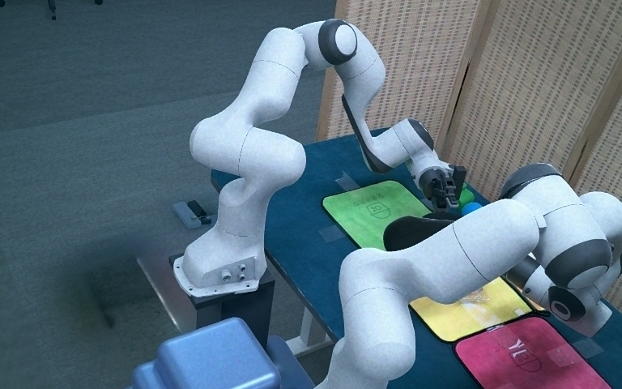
The point at [485, 143] or the black adapter located at [193, 208]: which one is nearer the camera? Answer in a sentence.
Comparing how far the point at [485, 143] and the black adapter located at [193, 208] are from the camera, the nearer is the point at [485, 143].
what is distance of the point at [304, 178] to the camera
Answer in a sentence.
The point at [304, 178] sits 6.8 ft from the camera.
how far away is the point at [474, 87] from the camera in this shot
Answer in a sentence.
Along the camera's viewing axis, the point at [474, 87] is 8.1 ft out.
How far does the camera sit from the point at [547, 178]? Answer in a sentence.
The estimated depth of the point at [547, 178] from the camera is 3.7 ft.
How far back from the lens is the point at [492, 147]? Answer in a sentence.
Measured from the camera, the point at [492, 147] is 8.1 ft away.
Checking: how far is the point at [270, 74] from the black adapter located at [193, 208]? Answer in a sentence.
A straight line from the point at [270, 74] to the black adapter located at [193, 208] would be 5.2 ft long.
Which is the closer of the two, the point at [270, 74] or the point at [509, 186]? Answer in a sentence.
Of the point at [270, 74] and the point at [509, 186], nearest the camera position is the point at [509, 186].
